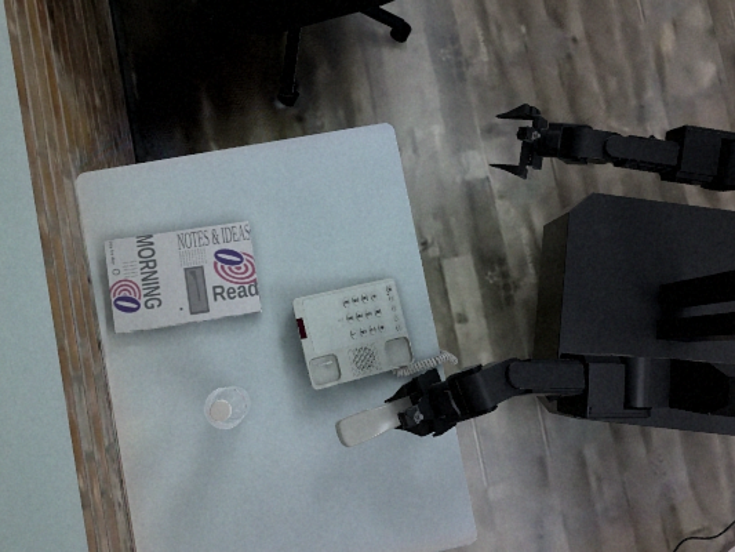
Next: depth of the spot at pixel column 401, row 101 minus depth of the white coiled phone cord near column 418, row 366.
Answer: 0.85m
Next: depth of the spot at pixel column 197, row 102 minus depth of the spot at pixel column 242, row 538.
Answer: 0.85m
Next: depth of the spot at pixel column 499, row 180 minus depth of the spot at pixel column 149, row 508.
Answer: 0.92m
Next: depth of the spot at pixel column 433, row 254 minus depth of the spot at pixel column 94, row 64.
Answer: 0.45m
What is the distance between the white coiled phone cord near column 418, row 366 and the spot at pixel column 242, row 538, measured point to point?
Answer: 0.44m
